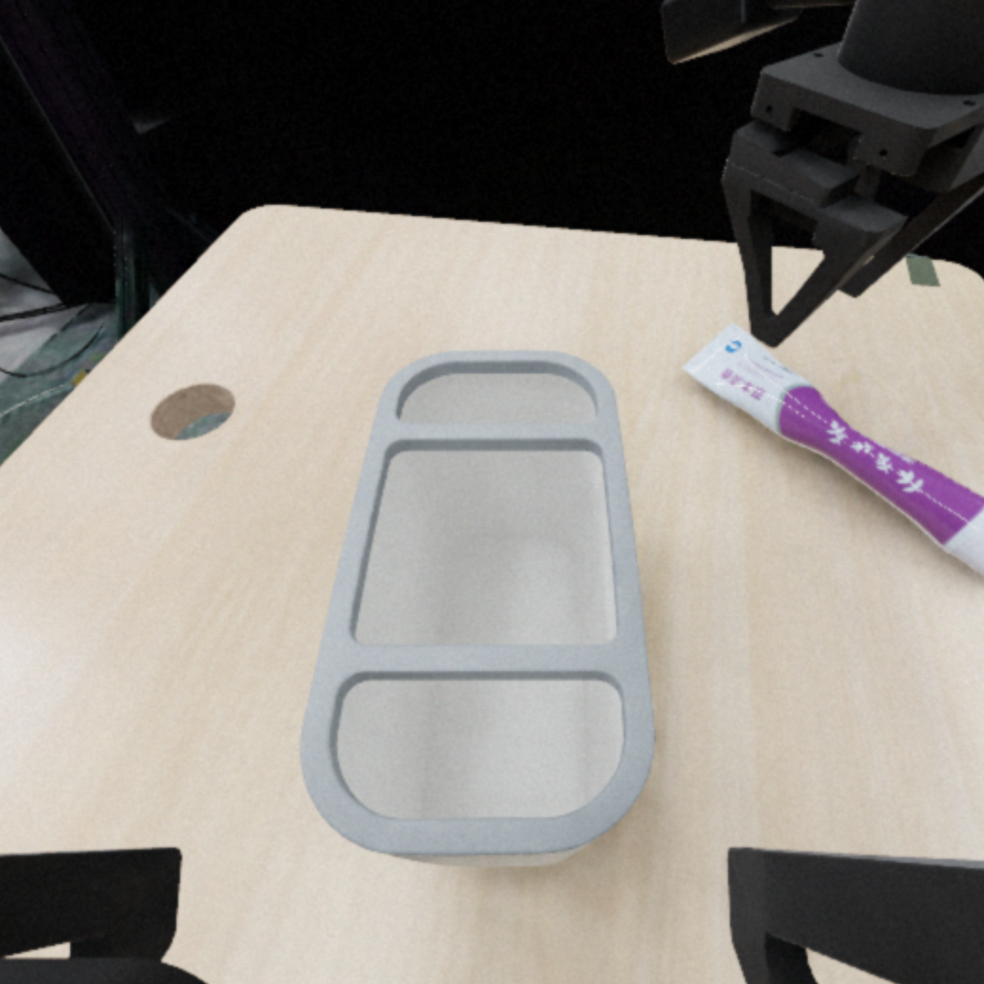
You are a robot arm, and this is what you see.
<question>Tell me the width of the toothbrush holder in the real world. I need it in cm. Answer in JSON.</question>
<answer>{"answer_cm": 7.8}</answer>
